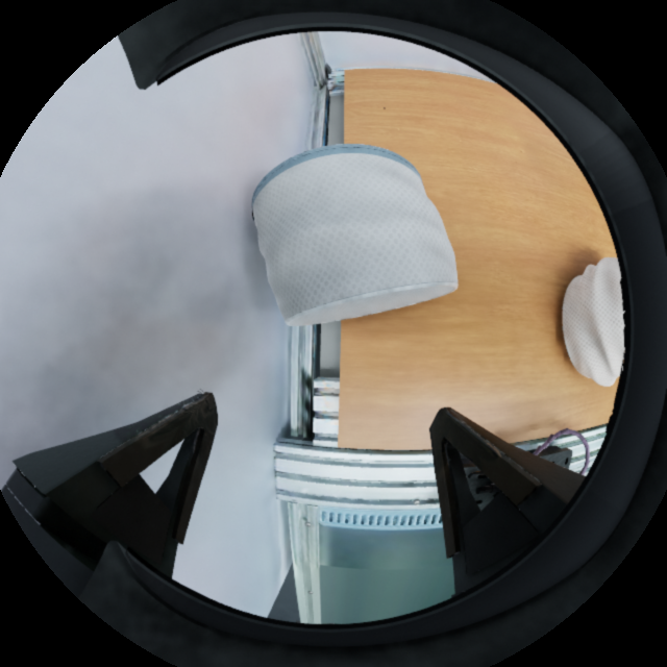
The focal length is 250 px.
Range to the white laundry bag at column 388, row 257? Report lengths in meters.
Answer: Roughly 0.143 m.
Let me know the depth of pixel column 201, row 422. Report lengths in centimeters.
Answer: Estimated at 8.2 cm.
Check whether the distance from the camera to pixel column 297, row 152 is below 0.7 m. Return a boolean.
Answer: true
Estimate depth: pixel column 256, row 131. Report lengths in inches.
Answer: Its depth is about 8.1 in.
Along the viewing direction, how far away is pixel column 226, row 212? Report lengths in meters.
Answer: Somewhere near 0.185 m.
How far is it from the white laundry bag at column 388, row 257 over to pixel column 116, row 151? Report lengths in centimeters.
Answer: I'd say 16.6 cm.
